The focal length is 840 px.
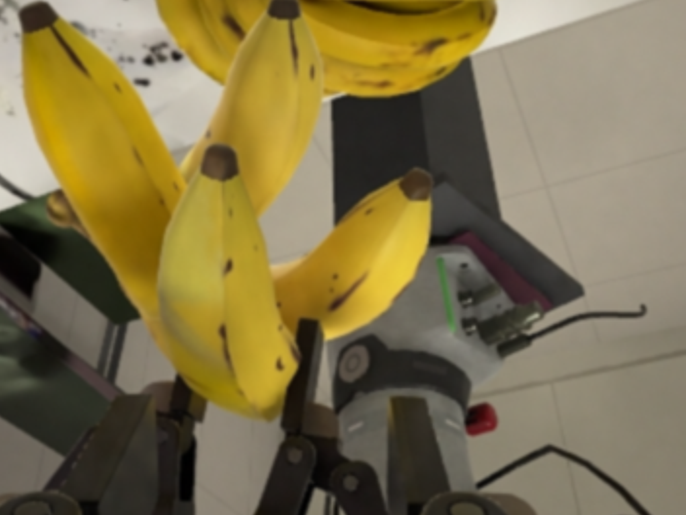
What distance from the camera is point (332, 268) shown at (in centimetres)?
27.6

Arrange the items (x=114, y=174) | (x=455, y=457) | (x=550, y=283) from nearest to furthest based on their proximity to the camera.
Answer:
(x=114, y=174) → (x=455, y=457) → (x=550, y=283)

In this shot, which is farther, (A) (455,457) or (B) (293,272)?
(A) (455,457)

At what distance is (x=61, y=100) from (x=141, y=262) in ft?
0.199

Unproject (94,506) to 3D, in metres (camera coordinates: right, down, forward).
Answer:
(-0.035, 0.035, 0.119)

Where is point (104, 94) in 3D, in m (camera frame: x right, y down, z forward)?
(-0.065, -0.045, 0.226)

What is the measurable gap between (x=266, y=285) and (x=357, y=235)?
0.042m

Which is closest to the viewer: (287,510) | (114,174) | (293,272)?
(114,174)

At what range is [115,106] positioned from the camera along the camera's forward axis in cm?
23.0

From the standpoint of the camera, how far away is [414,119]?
887 mm

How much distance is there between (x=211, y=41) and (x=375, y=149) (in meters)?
0.436

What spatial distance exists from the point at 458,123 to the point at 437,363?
0.338m

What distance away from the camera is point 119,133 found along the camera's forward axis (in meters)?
0.232

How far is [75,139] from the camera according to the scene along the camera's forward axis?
8.98 inches

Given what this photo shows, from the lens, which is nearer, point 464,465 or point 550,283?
point 464,465

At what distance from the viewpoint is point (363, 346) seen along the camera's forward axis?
0.731 meters

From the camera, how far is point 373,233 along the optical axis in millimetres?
257

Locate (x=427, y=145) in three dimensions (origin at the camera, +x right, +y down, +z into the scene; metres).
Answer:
(0.087, -0.115, 0.855)

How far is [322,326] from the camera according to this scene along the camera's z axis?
29.9 cm

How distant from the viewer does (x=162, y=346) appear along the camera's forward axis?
0.353 m

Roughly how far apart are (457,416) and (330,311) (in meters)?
0.450

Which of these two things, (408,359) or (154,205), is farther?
(408,359)

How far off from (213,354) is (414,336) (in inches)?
19.89
